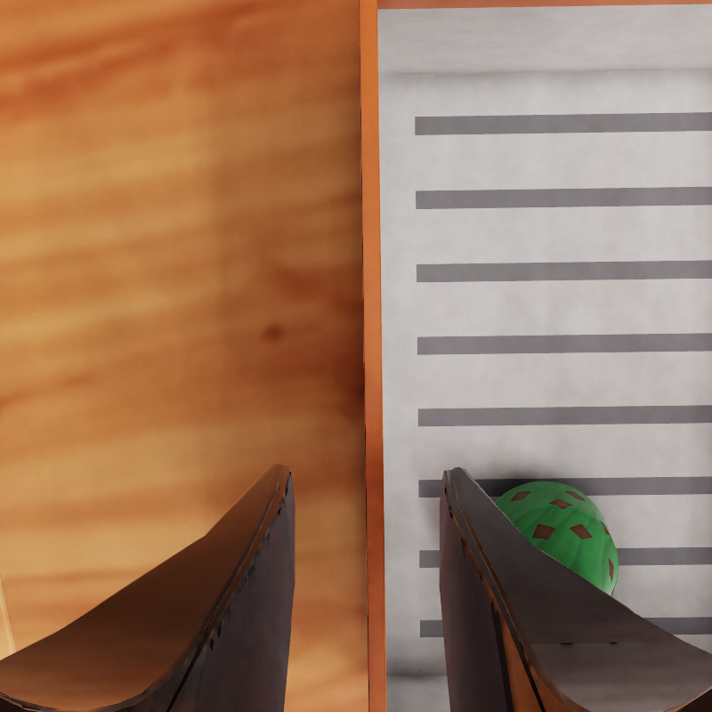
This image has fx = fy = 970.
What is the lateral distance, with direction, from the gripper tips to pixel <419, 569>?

1.1 cm right.

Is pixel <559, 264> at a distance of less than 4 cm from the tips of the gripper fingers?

Nope.

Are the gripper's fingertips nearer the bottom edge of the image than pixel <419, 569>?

Nope.

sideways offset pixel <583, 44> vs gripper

4.1 cm right.

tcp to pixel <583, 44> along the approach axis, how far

Around 8.6 cm.

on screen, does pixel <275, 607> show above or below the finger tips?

Below.

